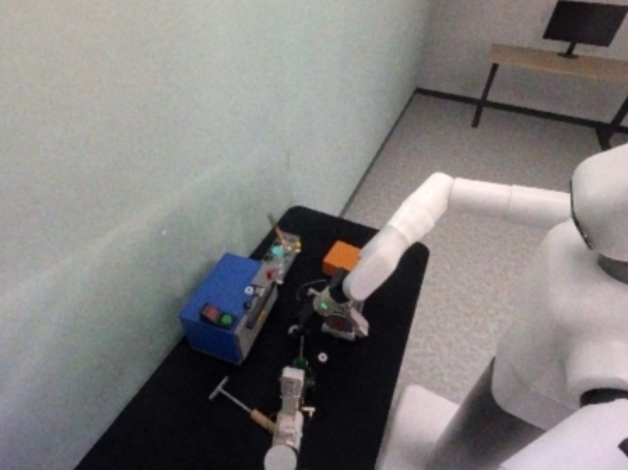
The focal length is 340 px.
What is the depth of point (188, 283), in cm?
93.4
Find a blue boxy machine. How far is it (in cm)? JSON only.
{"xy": [230, 332], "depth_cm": 80.8}
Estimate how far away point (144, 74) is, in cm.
61.5
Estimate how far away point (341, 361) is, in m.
0.931
